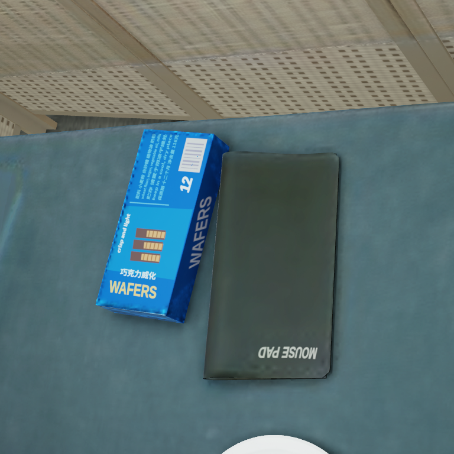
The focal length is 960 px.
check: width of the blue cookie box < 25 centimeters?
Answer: Yes.
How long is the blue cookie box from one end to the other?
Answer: Approx. 21.7 centimeters.
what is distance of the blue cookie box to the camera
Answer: Approx. 106.2 centimeters.
